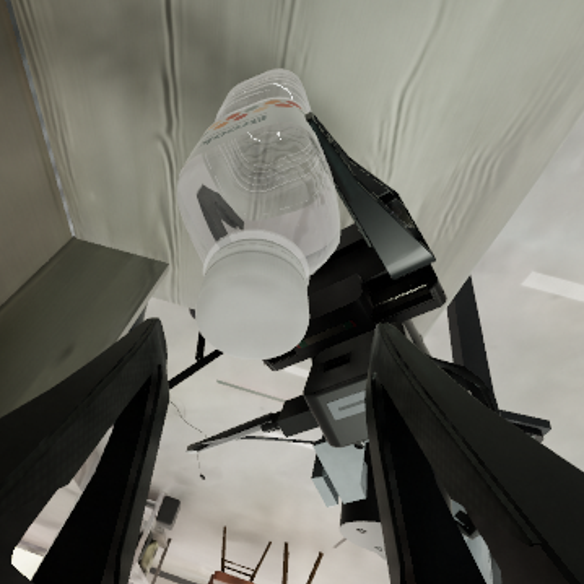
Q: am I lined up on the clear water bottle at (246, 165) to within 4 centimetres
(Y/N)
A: Y
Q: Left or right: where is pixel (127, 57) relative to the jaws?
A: left
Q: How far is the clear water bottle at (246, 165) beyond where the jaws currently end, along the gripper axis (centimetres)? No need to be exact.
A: 6
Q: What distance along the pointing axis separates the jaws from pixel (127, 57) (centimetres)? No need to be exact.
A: 30
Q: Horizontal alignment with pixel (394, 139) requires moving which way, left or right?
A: right
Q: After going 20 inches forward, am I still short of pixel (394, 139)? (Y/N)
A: N
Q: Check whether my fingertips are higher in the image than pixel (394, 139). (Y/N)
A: N
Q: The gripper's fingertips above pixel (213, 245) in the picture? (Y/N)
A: N
